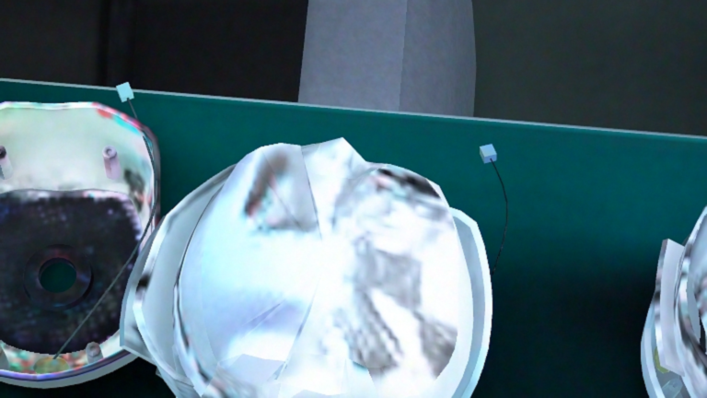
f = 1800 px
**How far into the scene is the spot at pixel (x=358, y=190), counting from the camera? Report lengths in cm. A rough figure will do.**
About 46 cm.

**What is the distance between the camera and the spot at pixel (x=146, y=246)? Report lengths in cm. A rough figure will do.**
49 cm from the camera.

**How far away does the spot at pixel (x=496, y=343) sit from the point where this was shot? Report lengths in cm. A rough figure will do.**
Approximately 55 cm.

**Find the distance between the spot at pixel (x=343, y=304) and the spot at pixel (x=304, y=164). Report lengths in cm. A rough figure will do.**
Looks like 4 cm.

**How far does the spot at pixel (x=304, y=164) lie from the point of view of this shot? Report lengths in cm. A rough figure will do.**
It's about 46 cm away.

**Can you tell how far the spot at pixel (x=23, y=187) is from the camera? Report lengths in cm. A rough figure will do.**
I'd estimate 56 cm.

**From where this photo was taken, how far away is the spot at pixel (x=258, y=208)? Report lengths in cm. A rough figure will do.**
The camera is 45 cm from the spot at pixel (x=258, y=208).

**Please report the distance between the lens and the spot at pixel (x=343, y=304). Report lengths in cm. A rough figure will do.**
About 44 cm.

